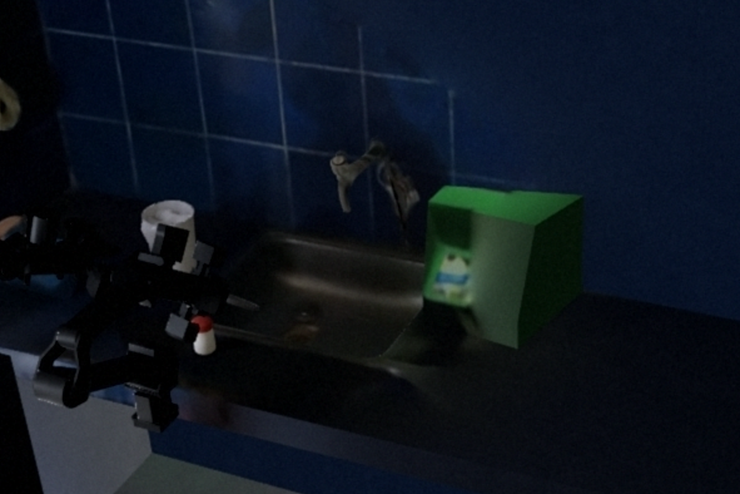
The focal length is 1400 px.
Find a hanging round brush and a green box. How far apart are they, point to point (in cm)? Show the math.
Hanging round brush: pixel (3, 117), depth ~ 292.4 cm
Green box: pixel (535, 272), depth ~ 275.3 cm
Difference across the image ~ 114.4 cm
Depth difference = 292.4 - 275.3 = 17.1 cm
Total distance = sqrt(difference across the image**2 + depth difference**2) = sqrt(114.4**2 + 17.1**2) = 115.7 cm
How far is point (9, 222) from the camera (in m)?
3.080
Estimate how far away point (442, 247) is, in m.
2.802
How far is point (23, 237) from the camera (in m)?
2.710
